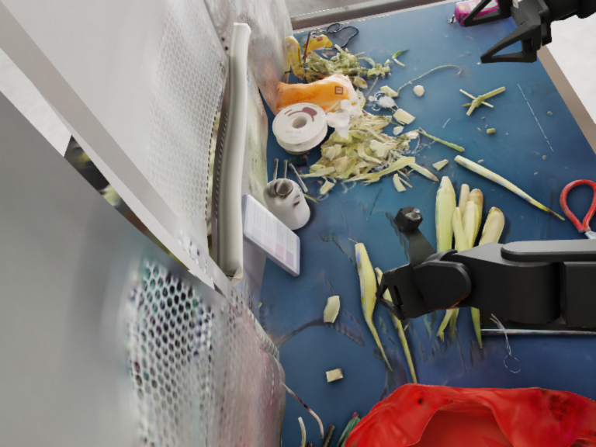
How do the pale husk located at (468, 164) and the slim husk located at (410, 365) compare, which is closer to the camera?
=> slim husk
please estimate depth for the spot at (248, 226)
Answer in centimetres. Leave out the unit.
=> 60.5
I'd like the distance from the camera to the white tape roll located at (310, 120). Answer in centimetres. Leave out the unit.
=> 82.5
